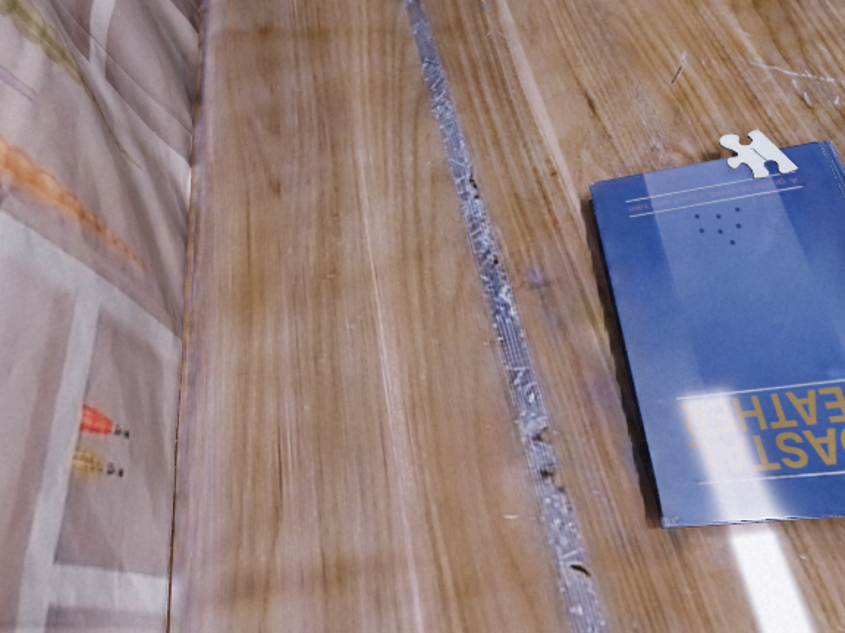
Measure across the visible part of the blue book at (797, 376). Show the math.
Real size ≈ 22.7 cm
Endpoints: (751, 171), (829, 518)
Size in pixels = √((829 - 751)² + (518 - 171)²) = 356 px
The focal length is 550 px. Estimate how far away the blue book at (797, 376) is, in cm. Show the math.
Depth = focal length · real size / size in pixels = 550 · 22.7 / 356 = 35.1 cm
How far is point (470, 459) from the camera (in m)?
0.376
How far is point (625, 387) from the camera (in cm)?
37.0
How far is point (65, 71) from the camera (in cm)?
39.5
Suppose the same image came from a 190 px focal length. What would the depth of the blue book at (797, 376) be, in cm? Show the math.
Depth = focal length · real size / size in pixels = 190 · 22.7 / 356 = 12.1 cm
